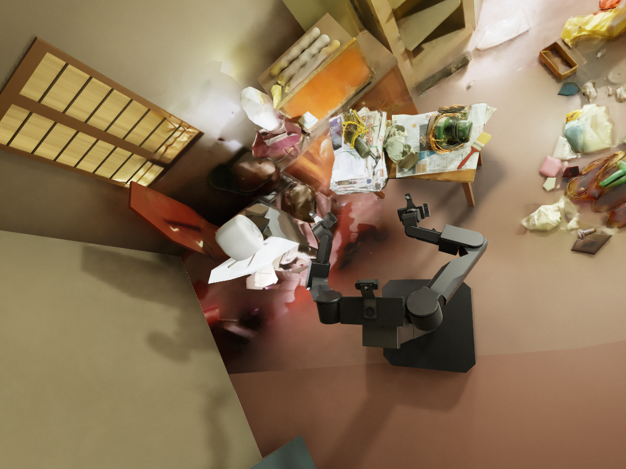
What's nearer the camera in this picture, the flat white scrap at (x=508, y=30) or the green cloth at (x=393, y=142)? The green cloth
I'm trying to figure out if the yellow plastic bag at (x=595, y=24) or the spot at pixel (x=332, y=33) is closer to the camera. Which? The spot at pixel (x=332, y=33)
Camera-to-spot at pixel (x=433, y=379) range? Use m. 2.43 m
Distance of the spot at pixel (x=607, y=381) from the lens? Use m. 1.98 m
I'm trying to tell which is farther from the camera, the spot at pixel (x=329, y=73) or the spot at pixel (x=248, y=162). The spot at pixel (x=248, y=162)
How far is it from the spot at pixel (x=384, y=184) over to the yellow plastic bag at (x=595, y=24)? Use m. 1.85 m
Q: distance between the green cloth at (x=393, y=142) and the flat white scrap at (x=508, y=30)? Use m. 1.56 m
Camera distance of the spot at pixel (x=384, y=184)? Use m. 2.06 m
